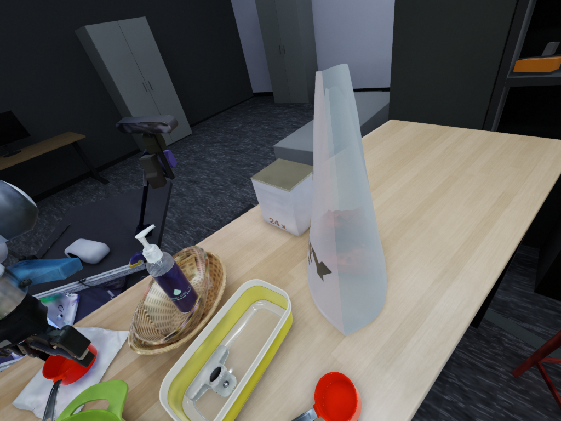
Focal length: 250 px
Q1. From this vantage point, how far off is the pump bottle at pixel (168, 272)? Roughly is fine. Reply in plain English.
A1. I'd say 46 cm.

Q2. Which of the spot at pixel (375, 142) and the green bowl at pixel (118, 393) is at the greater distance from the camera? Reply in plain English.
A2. The spot at pixel (375, 142), I'd say.

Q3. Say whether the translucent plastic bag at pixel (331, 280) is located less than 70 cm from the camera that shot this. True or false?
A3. True

